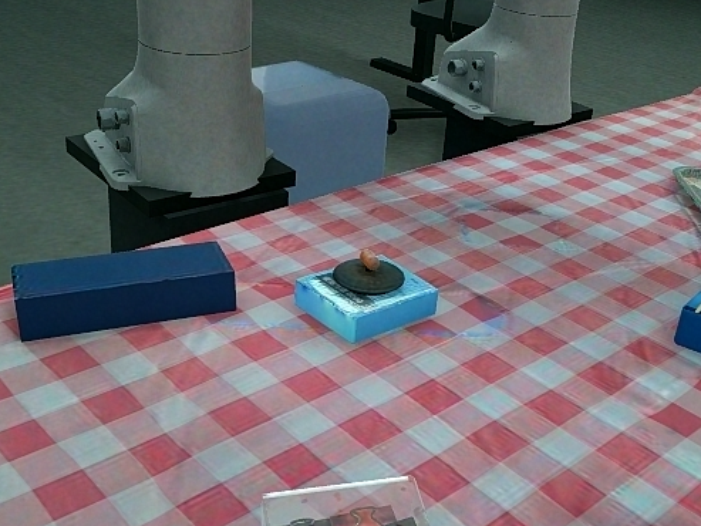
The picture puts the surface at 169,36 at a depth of 87 cm.
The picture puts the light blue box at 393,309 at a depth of 73 cm.
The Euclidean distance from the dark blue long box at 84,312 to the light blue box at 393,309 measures 23 cm.
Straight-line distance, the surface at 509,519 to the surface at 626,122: 85 cm.
